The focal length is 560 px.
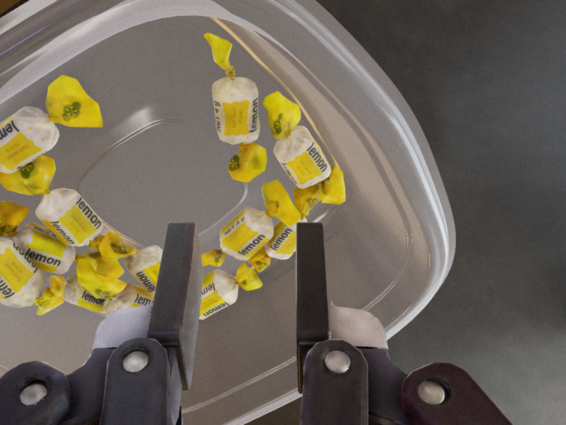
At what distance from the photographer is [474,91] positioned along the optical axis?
222 mm

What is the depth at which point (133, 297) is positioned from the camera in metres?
0.231

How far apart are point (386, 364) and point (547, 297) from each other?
25.5 centimetres

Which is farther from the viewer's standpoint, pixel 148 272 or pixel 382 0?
pixel 148 272

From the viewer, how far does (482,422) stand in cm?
9.9

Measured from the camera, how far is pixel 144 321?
12.2cm

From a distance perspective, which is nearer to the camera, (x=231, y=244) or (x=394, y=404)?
(x=394, y=404)

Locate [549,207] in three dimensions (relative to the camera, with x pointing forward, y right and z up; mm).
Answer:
(278, 131, 2)

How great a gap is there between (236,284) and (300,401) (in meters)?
0.131

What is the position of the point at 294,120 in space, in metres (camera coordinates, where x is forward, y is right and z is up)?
(0.204, 0.004, 0.033)

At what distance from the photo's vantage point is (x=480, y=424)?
99 mm

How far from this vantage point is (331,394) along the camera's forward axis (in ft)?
0.339

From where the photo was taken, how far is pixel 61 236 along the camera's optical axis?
0.206 meters

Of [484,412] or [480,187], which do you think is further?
[480,187]

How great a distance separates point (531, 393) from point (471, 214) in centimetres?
21.2

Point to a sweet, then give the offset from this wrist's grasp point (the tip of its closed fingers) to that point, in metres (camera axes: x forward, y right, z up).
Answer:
[249, 163], offset (0.056, -0.003, 0.027)

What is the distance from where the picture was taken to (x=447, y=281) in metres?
0.299

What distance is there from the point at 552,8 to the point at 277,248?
0.138 metres
